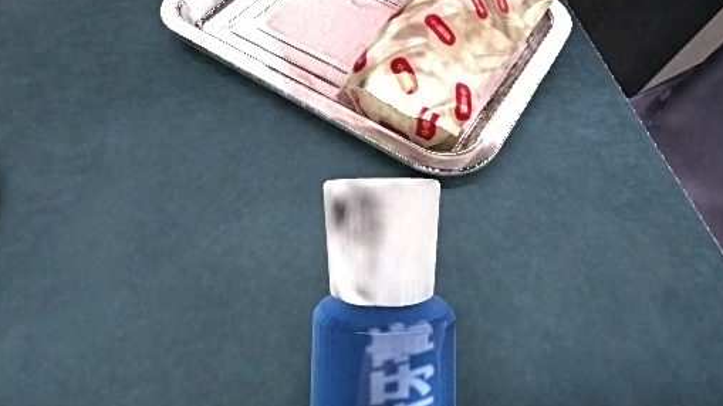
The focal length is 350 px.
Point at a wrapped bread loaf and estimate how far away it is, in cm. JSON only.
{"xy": [426, 75], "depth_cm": 17.7}
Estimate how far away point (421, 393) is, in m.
0.075
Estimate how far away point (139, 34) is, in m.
0.257
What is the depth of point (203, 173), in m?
0.204
